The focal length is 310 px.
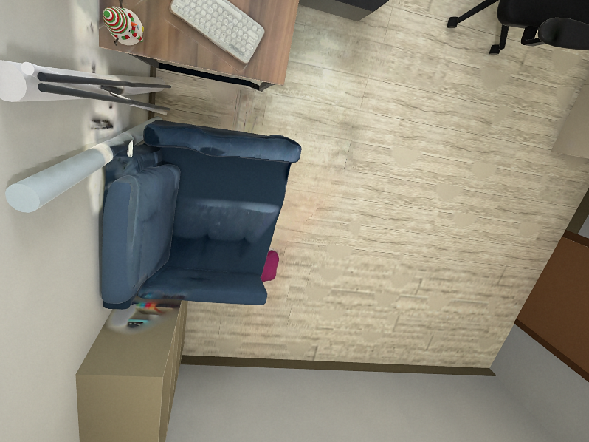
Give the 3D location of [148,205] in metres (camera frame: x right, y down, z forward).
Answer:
(-0.591, -0.065, 1.194)

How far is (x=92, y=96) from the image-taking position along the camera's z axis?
73.9cm

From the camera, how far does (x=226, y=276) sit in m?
1.689

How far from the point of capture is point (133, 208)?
43.01 inches

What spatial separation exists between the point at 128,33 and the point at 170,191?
2.131 ft

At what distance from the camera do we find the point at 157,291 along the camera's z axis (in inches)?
58.72

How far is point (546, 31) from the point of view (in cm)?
135.1

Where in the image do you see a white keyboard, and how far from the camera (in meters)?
[226, 26], 1.002 meters

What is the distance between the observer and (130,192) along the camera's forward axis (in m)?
1.058

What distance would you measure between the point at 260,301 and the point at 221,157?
2.531ft

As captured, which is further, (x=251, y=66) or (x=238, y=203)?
(x=238, y=203)

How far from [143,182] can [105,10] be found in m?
0.532

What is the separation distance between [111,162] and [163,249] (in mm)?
559

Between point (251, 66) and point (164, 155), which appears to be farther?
point (164, 155)

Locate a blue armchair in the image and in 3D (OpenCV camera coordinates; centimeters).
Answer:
(209,222), at (-45.2, 0.5, 159.1)

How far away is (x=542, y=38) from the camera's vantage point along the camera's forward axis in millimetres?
1365

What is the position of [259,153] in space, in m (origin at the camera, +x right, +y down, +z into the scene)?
(-0.156, -0.292, 1.314)

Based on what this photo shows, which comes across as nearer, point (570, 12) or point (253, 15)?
point (253, 15)

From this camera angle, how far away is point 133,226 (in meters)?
1.129
